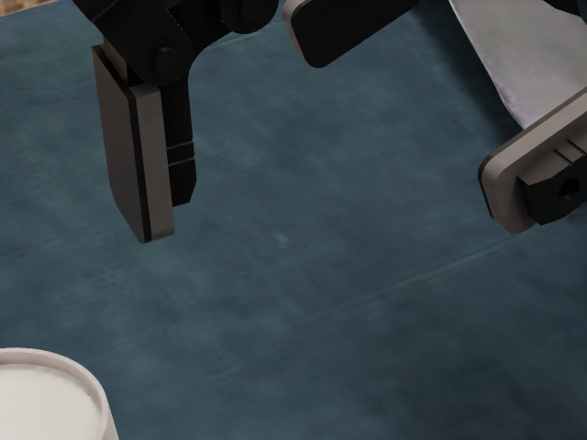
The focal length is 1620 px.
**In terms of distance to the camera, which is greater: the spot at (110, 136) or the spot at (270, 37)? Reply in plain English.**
It would be the spot at (270, 37).

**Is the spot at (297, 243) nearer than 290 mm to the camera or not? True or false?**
False.

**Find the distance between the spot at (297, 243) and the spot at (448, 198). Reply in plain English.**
~63 mm

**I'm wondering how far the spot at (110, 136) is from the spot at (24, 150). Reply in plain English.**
Straight line: 329 mm.

